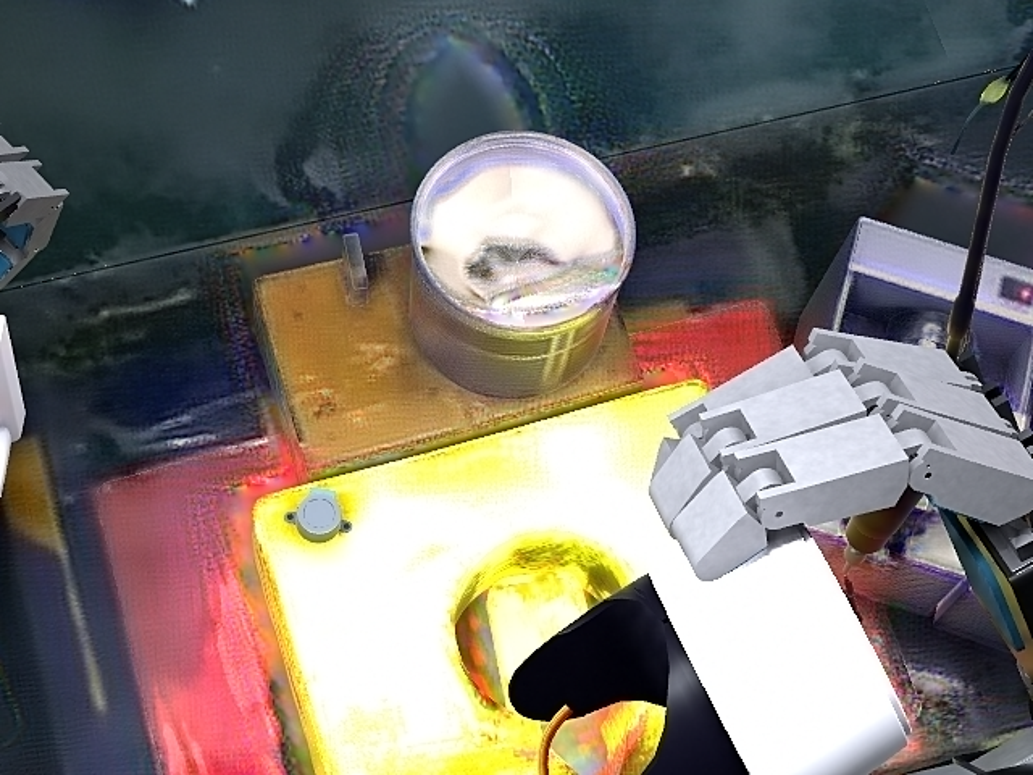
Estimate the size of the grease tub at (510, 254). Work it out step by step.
Actual size ≈ 15.9 cm
Edges: (522, 131), (522, 398)
Size in the image = 398 − 131 = 267 px
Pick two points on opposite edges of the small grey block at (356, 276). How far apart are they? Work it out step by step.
Actual size ≈ 4.4 cm
Edges: (348, 234), (362, 305)
Size in the image = √((362 − 348)² + (305 − 234)²) = 72 px
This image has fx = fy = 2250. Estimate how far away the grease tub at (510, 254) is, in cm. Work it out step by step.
Depth = focal length × actual size ÷ size in the image = 2250 × 15.9 ÷ 267 = 134.0 cm
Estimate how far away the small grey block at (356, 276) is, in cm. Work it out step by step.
Depth = focal length × actual size ÷ size in the image = 2250 × 4.4 ÷ 72 = 137.5 cm
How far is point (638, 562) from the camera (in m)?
1.305
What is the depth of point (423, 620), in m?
1.278
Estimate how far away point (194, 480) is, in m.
1.383
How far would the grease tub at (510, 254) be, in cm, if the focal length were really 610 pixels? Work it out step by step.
Depth = focal length × actual size ÷ size in the image = 610 × 15.9 ÷ 267 = 36.3 cm
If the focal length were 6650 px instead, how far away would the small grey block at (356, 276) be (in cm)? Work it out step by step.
Depth = focal length × actual size ÷ size in the image = 6650 × 4.4 ÷ 72 = 406.4 cm
